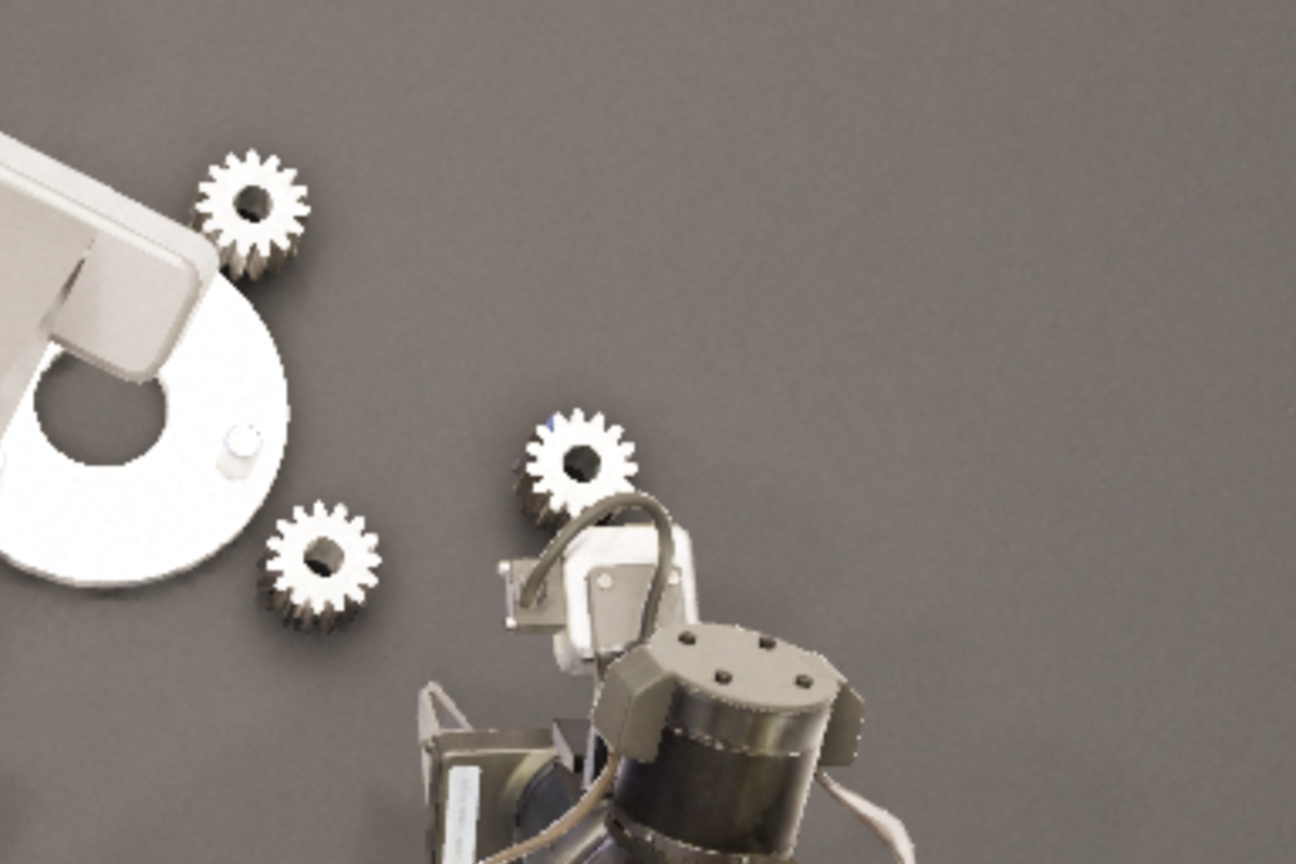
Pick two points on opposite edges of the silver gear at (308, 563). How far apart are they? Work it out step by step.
True size ≈ 4.3 cm
Edges: (267, 543), (370, 595)
Apparent size = √((370 - 267)² + (595 - 543)²) = 115 px
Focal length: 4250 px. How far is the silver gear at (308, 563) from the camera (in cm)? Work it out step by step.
Depth = focal length × true size / apparent size = 4250 × 4.3 / 115 = 158.9 cm
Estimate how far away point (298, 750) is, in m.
1.527
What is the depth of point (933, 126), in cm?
163.5
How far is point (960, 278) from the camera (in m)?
1.617
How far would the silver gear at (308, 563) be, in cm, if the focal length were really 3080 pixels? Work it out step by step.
Depth = focal length × true size / apparent size = 3080 × 4.3 / 115 = 115.2 cm
